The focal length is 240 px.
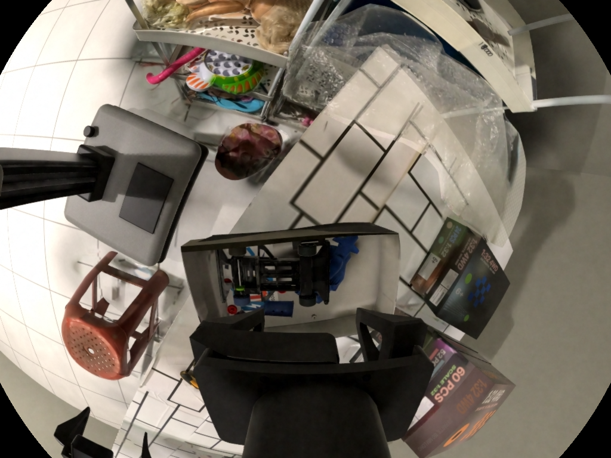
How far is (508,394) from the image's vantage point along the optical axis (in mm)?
228

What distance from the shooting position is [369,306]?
12.95 inches

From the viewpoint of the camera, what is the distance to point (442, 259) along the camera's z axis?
1.122ft

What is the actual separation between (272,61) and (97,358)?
0.94 m

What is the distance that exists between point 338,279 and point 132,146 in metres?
0.76

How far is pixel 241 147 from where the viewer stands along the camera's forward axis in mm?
819

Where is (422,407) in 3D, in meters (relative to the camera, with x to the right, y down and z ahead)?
(0.155, 0.237, 0.222)

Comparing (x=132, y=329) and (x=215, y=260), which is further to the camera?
(x=132, y=329)

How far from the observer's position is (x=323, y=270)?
0.915 feet

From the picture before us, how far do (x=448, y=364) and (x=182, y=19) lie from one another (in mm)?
713

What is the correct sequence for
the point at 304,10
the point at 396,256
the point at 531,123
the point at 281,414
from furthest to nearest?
the point at 531,123, the point at 304,10, the point at 396,256, the point at 281,414

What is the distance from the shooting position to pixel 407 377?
78 mm

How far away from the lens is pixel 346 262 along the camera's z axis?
0.29m

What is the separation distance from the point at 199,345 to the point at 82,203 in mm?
906

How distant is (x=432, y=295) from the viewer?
0.32 m

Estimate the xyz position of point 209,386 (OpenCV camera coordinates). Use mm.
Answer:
(-41, 67, 79)

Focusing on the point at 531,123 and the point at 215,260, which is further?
the point at 531,123
